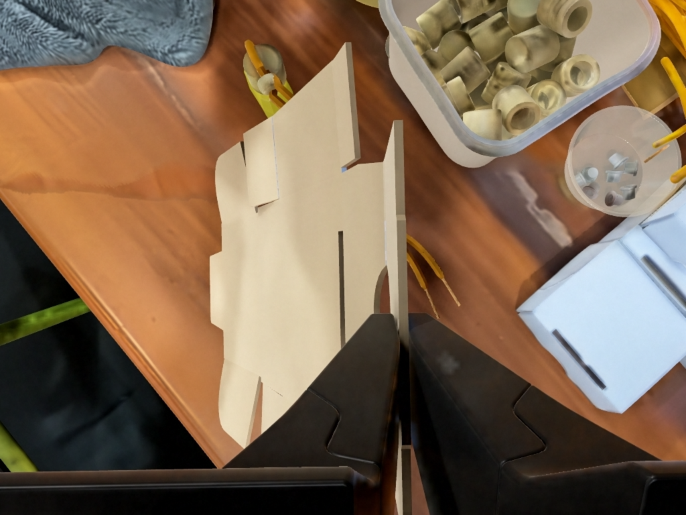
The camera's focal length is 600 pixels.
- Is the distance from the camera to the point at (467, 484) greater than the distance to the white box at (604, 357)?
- No
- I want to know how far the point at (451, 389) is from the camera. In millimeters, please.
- About 74 mm.
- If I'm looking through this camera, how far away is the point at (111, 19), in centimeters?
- It's about 36.6 cm away.
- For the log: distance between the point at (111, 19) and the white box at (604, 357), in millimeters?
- Straight line: 350 mm.
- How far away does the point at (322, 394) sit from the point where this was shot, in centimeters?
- It's roughly 7.3 cm from the lens.
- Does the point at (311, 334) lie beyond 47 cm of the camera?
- No
